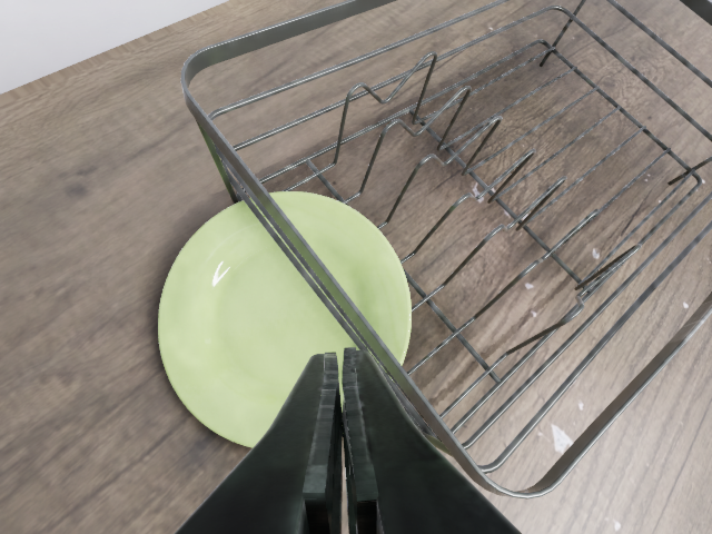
left or right from the fingertips to the grey wire dish rack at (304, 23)	left
L/R of the surface at (33, 280) w.r.t. gripper	left
offset from gripper axis to the surface at (108, 481)	12.6 cm to the left and 14.2 cm down
the grey wire dish rack depth along approach from the gripper tips	20.5 cm
gripper approach offset of the surface at (108, 481)	6.9 cm
the surface at (705, 441) horizontal offset from tool tip	26.2 cm to the right
the surface at (705, 441) offset from the fingertips along pointing direction	11.9 cm
